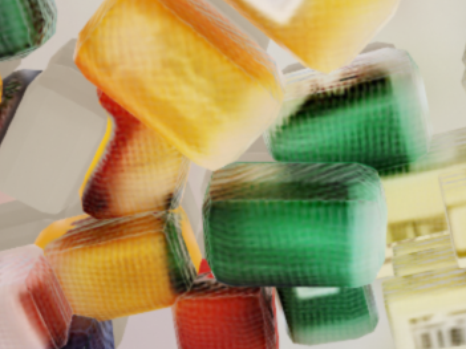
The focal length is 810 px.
Side to side, the width of the orange block at (218, 85) is about 0.025 meters.
The real width of the green block at (332, 210) is roughly 0.036 meters.
In terms of distance to the camera, between the cream eraser at (413, 309) and the green block at (332, 210) the larger belongs to the cream eraser.
The real-world length of the orange block at (218, 85) comes to approximately 0.037 meters.
Along the camera's viewing axis, the orange block at (218, 85) is 0.146 meters out.
